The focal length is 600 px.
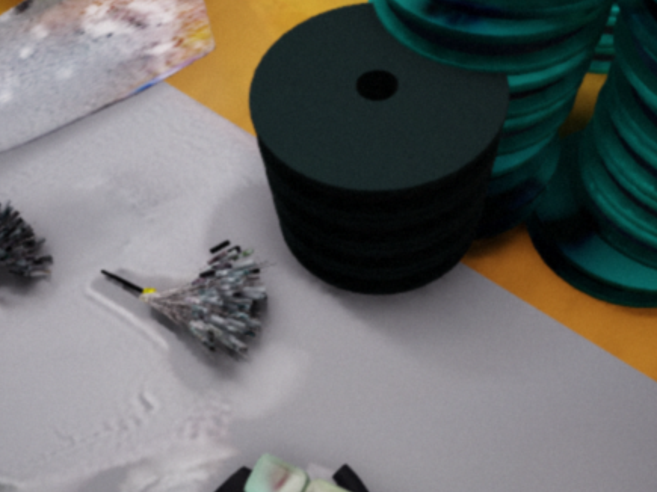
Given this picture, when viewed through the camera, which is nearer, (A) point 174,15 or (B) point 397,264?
(B) point 397,264

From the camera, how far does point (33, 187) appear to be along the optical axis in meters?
0.257

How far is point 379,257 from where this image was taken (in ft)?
0.660

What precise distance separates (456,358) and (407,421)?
2.8 cm

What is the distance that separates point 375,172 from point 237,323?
0.233 feet

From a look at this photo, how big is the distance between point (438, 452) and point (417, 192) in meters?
0.084

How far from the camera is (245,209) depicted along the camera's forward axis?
0.243 m

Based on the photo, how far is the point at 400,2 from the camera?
7.08 inches

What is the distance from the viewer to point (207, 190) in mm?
250

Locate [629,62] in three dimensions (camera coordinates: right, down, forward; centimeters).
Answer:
(8.9, -5.5, 17.7)

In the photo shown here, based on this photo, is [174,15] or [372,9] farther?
[174,15]

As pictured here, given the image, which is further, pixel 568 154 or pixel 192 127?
pixel 192 127

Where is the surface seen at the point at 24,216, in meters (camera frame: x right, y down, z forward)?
(-0.125, -0.012, 0.250)

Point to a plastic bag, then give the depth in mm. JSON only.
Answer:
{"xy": [101, 36], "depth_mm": 296}

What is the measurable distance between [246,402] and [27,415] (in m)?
0.075

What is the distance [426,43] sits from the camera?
0.611 feet

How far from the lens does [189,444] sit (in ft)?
0.646

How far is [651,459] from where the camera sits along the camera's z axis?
0.602 ft
